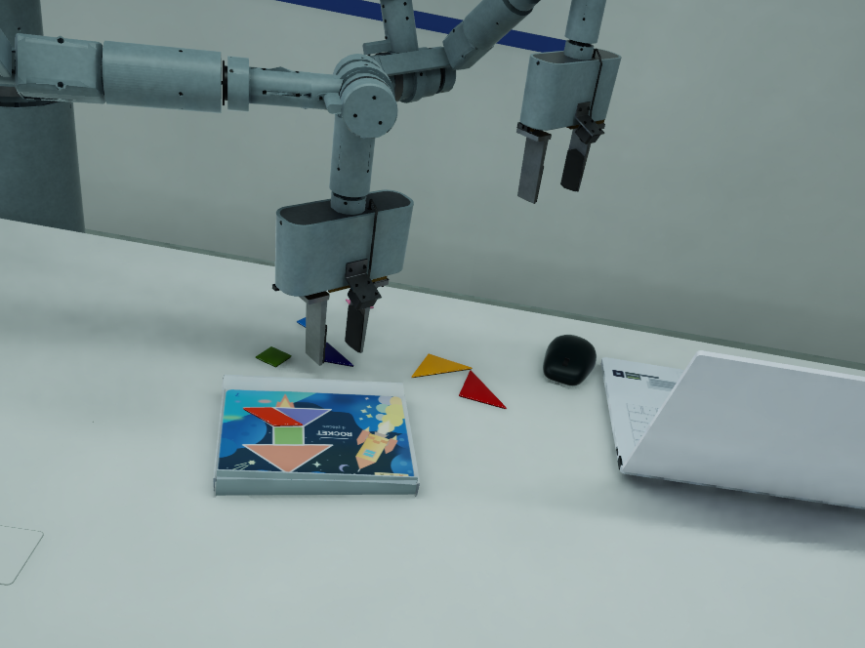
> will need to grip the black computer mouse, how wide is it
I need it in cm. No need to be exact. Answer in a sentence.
To fit around the black computer mouse, the fingers should spread 6 cm.
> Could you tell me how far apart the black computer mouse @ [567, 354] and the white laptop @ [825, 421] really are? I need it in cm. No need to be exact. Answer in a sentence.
Going straight from the black computer mouse @ [567, 354] to the white laptop @ [825, 421] covers 36 cm.
